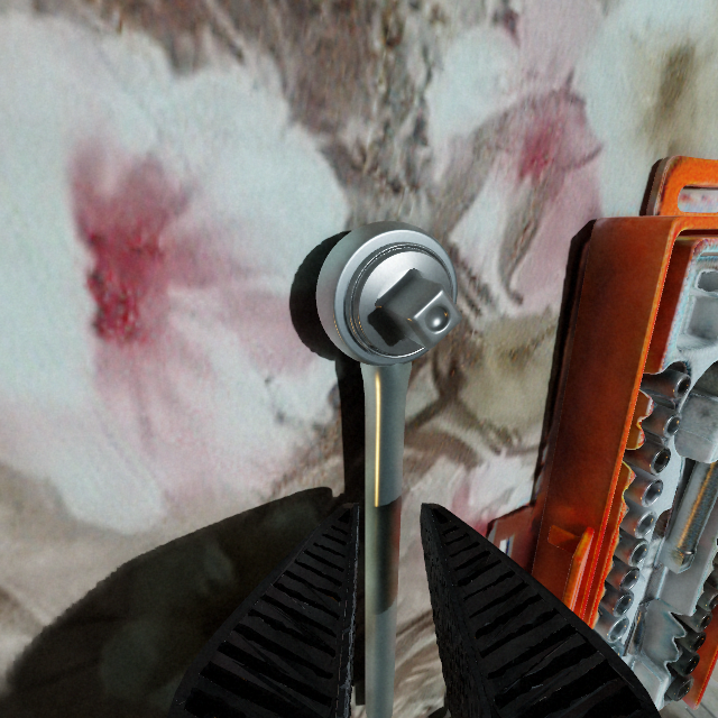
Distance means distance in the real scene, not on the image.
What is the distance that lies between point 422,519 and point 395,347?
0.163 feet

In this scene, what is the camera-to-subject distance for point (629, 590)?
0.15m

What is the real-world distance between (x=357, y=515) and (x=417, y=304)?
0.183 ft

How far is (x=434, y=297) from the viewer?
7.1 cm

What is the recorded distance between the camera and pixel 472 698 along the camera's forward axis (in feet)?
0.21

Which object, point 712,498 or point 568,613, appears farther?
point 712,498

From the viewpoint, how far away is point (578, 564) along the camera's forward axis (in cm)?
12.2

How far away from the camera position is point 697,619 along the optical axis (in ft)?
0.60

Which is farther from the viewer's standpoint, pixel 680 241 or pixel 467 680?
pixel 680 241

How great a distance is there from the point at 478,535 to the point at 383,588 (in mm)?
43

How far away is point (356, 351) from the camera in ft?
0.28

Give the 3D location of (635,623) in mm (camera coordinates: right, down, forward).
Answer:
(128, 123, 185)

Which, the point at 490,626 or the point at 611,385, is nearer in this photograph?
the point at 490,626

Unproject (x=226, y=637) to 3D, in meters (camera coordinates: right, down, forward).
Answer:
(-0.023, 0.049, 0.070)

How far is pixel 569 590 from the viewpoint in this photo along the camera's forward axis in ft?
0.41

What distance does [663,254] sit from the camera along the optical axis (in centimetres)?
10.4
